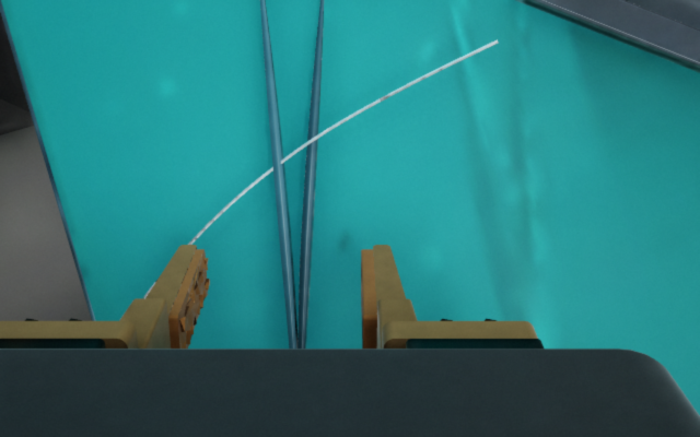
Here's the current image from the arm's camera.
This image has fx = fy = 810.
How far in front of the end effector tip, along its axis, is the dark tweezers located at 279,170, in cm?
3.2
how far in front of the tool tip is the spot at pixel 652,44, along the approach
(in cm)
4.8
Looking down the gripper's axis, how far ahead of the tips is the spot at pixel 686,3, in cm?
5.6
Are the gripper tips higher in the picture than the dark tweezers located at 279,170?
no
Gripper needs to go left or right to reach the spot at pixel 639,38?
right
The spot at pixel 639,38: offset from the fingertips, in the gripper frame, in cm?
right by 9.9 / up by 4.9 / forward by 4.9
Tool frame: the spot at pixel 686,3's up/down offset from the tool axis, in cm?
up by 5.8
